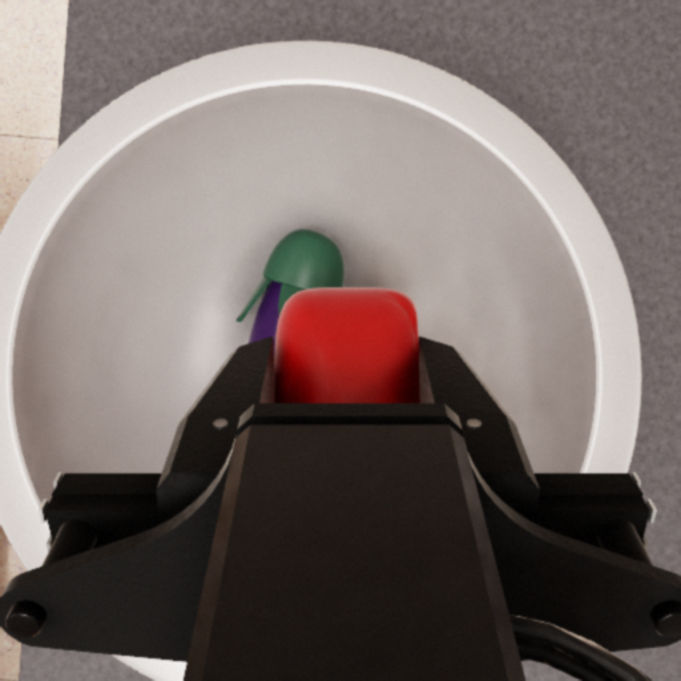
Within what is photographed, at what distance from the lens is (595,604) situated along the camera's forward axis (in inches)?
4.31

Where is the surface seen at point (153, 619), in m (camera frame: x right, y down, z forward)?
(-0.028, 0.041, 0.111)

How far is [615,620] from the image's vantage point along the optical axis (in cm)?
11.1

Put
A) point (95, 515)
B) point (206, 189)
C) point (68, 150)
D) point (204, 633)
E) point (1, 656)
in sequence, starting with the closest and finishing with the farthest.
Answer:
1. point (204, 633)
2. point (95, 515)
3. point (68, 150)
4. point (206, 189)
5. point (1, 656)

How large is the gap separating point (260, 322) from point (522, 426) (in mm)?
86

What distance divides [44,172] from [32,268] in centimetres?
2.5

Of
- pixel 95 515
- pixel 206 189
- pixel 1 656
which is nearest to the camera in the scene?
pixel 95 515

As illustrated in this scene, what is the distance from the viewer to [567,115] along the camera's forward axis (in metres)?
0.263

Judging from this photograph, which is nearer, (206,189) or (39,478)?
(39,478)

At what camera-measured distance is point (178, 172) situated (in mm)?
216

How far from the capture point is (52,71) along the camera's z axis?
2.838 ft

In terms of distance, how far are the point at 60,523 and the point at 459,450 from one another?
0.073 meters

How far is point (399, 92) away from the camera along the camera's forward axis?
0.192 meters

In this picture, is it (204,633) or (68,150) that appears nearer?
(204,633)

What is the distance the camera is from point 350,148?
22.0 centimetres

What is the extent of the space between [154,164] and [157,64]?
7.5 centimetres

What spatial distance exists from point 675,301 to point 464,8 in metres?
0.126

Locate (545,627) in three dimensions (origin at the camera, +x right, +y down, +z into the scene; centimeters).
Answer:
(2.3, 3.2, 8.3)

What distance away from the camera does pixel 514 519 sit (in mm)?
103

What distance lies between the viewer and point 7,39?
0.867 metres

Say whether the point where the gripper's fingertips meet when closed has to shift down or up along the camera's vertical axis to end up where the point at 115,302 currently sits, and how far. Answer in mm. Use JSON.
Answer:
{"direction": "up", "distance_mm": 21}

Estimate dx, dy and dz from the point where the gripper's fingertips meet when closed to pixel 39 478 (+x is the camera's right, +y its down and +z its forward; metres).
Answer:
(-0.078, 0.025, 0.021)

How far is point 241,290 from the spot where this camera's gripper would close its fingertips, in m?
0.092

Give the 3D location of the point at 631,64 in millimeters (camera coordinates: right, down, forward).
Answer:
(102, -97, 264)

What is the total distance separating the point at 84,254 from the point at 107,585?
0.404ft

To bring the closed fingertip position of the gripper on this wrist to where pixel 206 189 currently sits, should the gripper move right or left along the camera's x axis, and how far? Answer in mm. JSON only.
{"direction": "left", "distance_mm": 41}

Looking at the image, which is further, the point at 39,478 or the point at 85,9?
the point at 85,9
